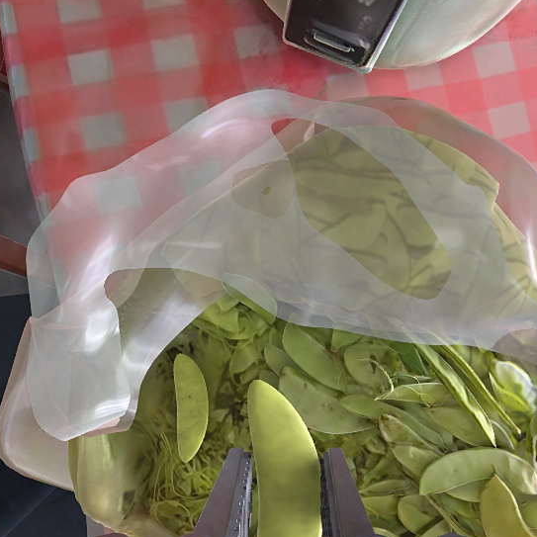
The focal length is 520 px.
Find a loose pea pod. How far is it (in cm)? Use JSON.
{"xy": [459, 474], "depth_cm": 35.5}
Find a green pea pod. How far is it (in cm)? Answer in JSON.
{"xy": [299, 468], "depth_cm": 18.0}
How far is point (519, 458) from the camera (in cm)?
35.5
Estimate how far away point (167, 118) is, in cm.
47.1
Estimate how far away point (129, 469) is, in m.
0.407
